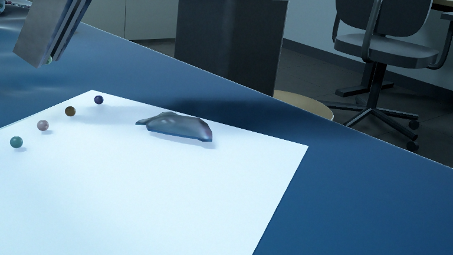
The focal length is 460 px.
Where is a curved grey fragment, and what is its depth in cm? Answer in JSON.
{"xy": [171, 127], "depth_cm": 34.9}
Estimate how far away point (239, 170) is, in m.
0.32
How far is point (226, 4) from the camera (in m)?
0.79
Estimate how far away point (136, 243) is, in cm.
23.2
